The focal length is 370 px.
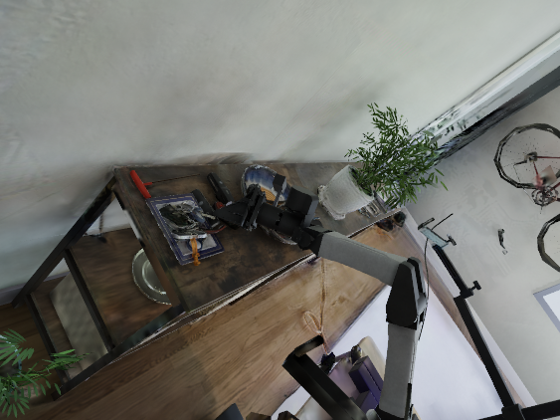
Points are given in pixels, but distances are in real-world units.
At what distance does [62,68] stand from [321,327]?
2105 mm

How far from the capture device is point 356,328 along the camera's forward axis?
2.592 m

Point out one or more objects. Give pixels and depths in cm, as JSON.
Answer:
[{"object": "black torch", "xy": [208, 210], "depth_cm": 90.5}]

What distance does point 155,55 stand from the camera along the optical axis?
607 millimetres

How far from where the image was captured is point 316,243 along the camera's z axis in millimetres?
834

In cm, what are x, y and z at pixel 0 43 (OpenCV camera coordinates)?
(-33.9, -20.2, 45.6)

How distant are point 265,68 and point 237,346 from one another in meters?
1.365

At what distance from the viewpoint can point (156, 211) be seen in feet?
2.608

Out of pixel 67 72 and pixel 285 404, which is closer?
pixel 67 72

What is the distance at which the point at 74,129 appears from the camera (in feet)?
2.166

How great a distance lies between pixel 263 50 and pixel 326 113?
0.537m

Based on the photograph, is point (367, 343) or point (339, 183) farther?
point (339, 183)

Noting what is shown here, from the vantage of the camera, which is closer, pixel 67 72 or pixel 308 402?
pixel 67 72

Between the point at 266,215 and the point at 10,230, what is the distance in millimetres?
579

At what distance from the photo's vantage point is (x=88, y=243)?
1.041 meters

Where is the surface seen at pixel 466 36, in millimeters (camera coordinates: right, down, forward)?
(652, -608, 1305)

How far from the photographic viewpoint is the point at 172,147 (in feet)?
2.954

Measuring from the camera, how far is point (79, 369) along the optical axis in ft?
3.683
